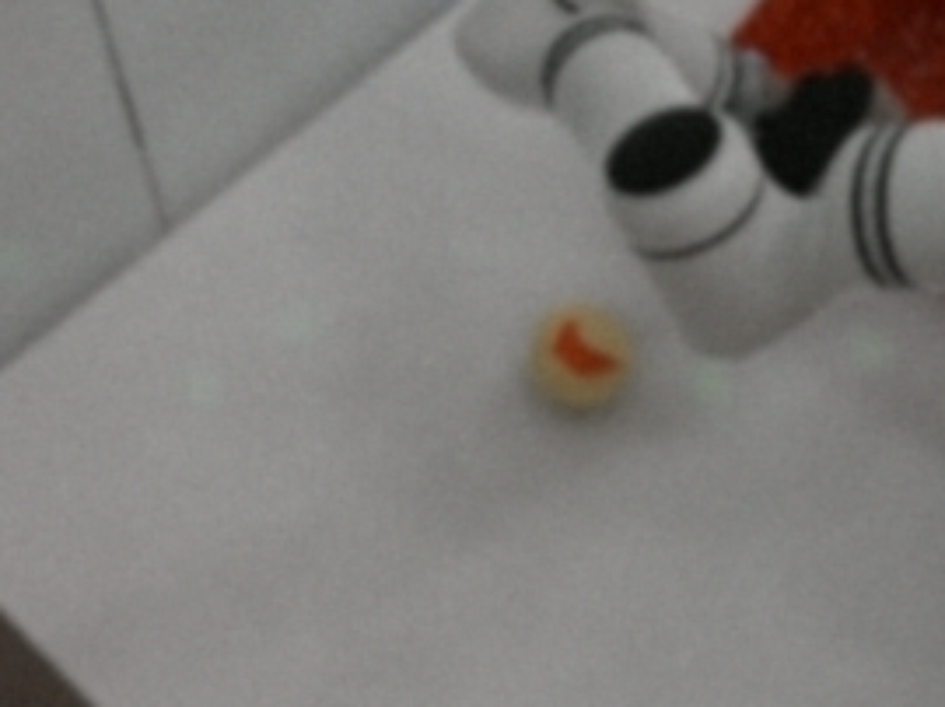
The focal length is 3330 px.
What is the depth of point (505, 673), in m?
1.862
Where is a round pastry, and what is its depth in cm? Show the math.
Location: (586, 372)
Edges: (528, 355), (632, 355)
Size in the image = 632 - 528 = 104 px
True size: about 5.9 cm
Depth = focal length * true size / size in the image = 3330 * 5.9 / 104 = 188.9 cm
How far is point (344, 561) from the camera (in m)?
1.891
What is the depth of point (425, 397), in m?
1.931
